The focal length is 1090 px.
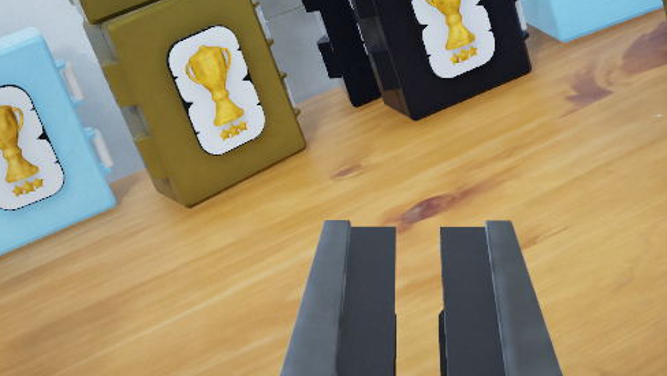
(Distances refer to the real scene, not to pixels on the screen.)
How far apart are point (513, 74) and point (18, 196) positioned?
0.322 meters

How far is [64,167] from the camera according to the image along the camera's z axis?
0.709m

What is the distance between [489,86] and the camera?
0.693 m

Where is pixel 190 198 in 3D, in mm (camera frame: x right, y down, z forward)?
(-87, 7, 671)

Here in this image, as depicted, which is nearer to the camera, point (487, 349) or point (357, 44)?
point (487, 349)

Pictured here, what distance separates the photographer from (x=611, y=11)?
2.401 ft

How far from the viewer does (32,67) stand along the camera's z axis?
2.258ft

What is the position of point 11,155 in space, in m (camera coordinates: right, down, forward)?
(-0.198, -0.020, 0.689)

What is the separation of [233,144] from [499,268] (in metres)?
0.521

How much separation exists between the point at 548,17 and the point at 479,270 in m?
0.603

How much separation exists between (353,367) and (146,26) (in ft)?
1.724

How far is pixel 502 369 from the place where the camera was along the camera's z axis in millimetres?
142

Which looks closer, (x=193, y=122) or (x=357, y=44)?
(x=193, y=122)

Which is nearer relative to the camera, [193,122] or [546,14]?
[193,122]

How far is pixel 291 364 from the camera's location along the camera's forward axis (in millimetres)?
144

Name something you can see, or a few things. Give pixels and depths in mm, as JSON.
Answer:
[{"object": "black box", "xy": [448, 3], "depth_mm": 659}, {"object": "light blue box", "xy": [41, 160], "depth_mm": 700}]

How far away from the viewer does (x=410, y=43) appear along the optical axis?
669 mm

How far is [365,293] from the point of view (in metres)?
0.161
